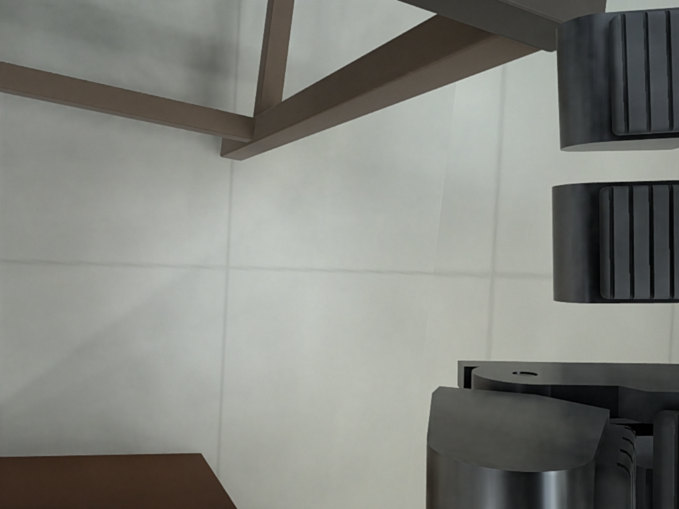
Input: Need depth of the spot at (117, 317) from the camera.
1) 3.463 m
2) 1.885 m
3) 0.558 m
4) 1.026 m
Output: 4
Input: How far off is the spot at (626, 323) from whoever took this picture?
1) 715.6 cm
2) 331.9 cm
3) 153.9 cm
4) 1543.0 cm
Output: 3
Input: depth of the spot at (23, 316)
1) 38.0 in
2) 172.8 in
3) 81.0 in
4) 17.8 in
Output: 1
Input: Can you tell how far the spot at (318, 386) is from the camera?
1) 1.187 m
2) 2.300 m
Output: 1
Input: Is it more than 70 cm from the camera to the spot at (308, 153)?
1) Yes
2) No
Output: 1
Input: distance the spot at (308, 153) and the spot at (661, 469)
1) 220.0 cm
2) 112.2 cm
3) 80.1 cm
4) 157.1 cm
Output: 2
